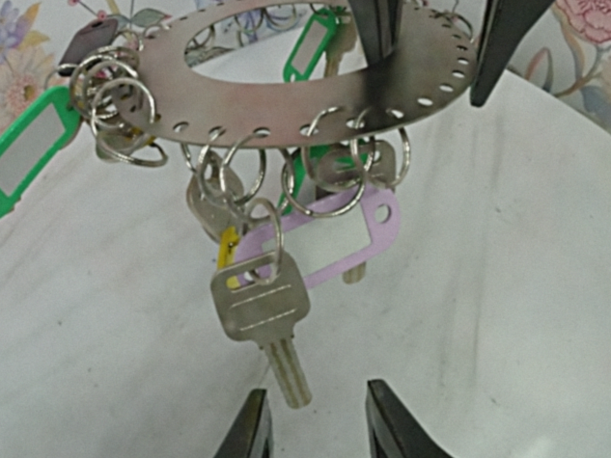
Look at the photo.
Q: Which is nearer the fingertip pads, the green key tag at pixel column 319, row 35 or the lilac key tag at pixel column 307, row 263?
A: lilac key tag
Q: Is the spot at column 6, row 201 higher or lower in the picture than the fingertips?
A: higher
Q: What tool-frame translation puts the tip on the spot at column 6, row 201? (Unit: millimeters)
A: 93 to the left, 58 up, 13 forward
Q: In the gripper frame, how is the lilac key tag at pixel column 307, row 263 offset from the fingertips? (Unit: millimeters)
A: 3 to the left, 38 up, 16 forward
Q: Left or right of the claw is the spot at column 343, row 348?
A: right
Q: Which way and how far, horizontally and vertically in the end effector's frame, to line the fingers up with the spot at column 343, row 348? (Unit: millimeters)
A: 23 to the right, 76 down
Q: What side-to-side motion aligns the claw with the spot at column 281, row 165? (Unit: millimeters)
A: 18 to the left
